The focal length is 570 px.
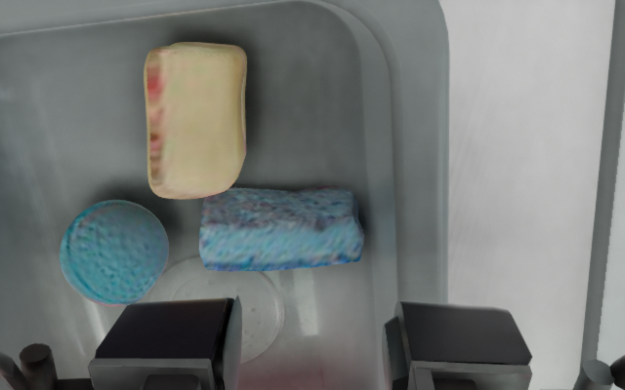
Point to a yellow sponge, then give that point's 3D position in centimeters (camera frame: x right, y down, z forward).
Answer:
(215, 146), at (-3.4, -1.7, 19.8)

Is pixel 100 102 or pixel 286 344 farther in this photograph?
pixel 286 344

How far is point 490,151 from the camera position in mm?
170

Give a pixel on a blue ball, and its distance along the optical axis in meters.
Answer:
(112, 273), 0.208 meters

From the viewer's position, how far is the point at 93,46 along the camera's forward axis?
0.696 ft

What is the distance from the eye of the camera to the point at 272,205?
228mm

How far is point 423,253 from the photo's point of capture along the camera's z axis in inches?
7.10

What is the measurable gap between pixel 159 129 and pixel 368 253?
9.9 centimetres

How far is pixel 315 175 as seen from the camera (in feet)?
0.78

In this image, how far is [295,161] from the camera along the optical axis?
0.23 meters

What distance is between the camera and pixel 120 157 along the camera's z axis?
0.765 ft

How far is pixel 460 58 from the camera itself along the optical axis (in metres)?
0.16

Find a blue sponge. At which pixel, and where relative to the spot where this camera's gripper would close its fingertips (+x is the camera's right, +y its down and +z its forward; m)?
(333,236), offset (0.009, -0.016, 0.074)

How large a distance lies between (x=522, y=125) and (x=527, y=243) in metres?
0.04

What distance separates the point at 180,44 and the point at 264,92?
36mm

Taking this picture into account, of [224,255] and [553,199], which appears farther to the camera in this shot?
[224,255]

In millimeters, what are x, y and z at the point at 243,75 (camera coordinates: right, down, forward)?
(-25, -43, 205)

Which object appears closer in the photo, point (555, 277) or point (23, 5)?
point (23, 5)

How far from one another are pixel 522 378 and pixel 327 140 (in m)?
0.14

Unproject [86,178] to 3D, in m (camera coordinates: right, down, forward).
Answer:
(-0.094, -0.007, 0.237)
